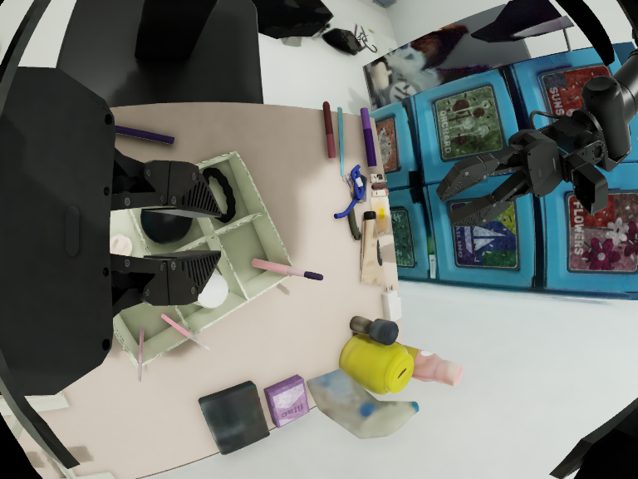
The black flat box at 228,428 appears at a camera distance of 12.4 in.
The 3D distance between point 582,279 and the grey pouch at 370,417 comes to 28.3 in.
In the real scene, the purple small box at 290,392 and the black flat box at 228,428 are separated by 4.5 in, point to point.
Depth comparison of the purple cylinder at 370,143 and the grey pouch at 370,417: the farther is the purple cylinder.
Taking point 159,266 as the reference, point 582,279 is farther away by 15.7 in.
By my estimate, the beige cosmetic tube at 367,275 is 19.6 in from the camera.
